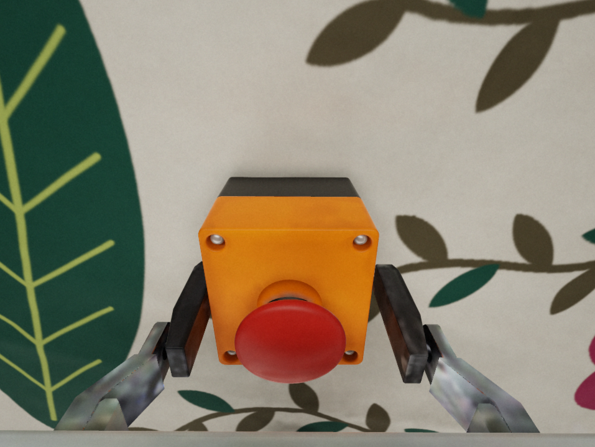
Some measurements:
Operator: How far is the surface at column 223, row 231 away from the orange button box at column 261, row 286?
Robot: 0.030 m
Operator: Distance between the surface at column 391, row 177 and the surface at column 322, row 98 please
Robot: 0.059 m
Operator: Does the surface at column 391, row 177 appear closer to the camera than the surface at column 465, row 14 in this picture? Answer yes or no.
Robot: no
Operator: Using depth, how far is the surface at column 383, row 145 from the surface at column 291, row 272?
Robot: 0.089 m
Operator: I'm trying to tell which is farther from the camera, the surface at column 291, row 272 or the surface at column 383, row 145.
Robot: the surface at column 383, row 145
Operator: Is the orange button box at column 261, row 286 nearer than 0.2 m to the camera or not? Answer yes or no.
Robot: yes
